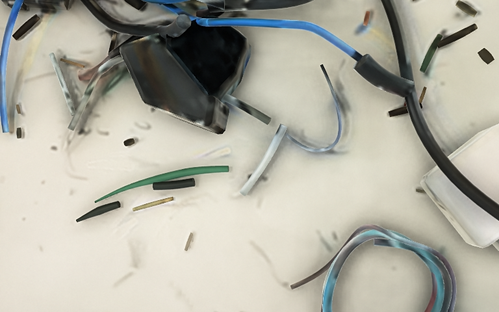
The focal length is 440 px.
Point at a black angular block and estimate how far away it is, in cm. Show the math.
Pixel: (186, 84)
Opposite edges: (122, 45), (238, 84)
Span in the image = √((238 − 122)² + (84 − 45)²) = 122 px
Physical span ≈ 5.7 cm
Depth = focal length × physical span / span in the image = 440 × 5.7 / 122 = 20.6 cm
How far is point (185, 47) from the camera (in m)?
0.19
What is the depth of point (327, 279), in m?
0.19
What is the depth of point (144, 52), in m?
0.20
